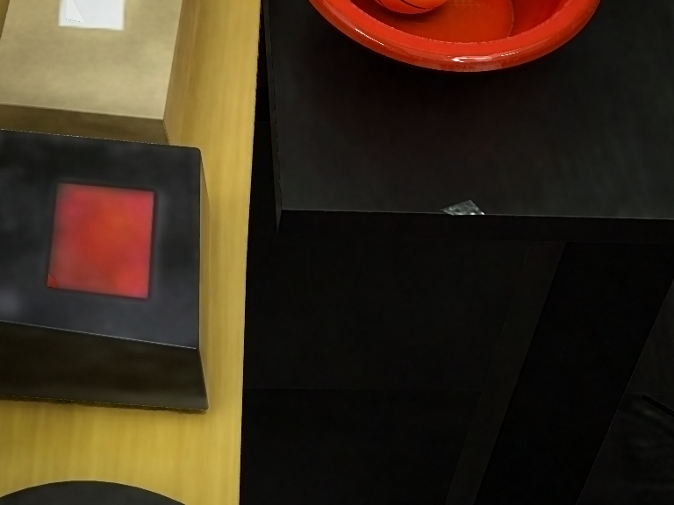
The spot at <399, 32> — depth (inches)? That's 42.3 inches.
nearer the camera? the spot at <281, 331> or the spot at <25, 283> The spot at <25, 283>, by the look of it.
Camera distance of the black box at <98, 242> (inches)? 36.6 inches or so.
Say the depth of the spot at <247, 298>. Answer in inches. Close to 76.6 inches.
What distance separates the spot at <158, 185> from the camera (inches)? I'd estimate 37.7 inches.
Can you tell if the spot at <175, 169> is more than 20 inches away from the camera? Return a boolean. True
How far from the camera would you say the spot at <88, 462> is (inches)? The spot at <88, 462> sits about 36.5 inches away.
